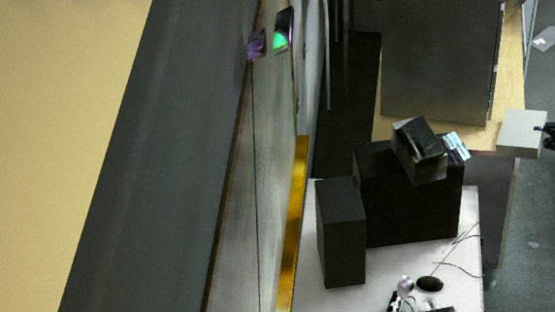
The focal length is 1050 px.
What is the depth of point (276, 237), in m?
3.714
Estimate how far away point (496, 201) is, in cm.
458.8
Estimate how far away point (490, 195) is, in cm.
456.6
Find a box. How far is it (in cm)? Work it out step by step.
Pixel: (426, 167)
Opposite edges: (401, 120), (436, 180)
Size in pixels = √((436 − 401)² + (180 − 120)²) = 69 px
True size ≈ 26.6 cm
Distance from the camera = focal length × true size / size in pixels = 1050 × 26.6 / 69 = 404.8 cm
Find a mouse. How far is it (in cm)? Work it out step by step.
Pixel: (435, 282)
Opposite edges: (416, 284), (443, 284)
Size in pixels = 443 − 416 = 27 px
True size ≈ 10.4 cm
Distance from the camera = focal length × true size / size in pixels = 1050 × 10.4 / 27 = 404.4 cm
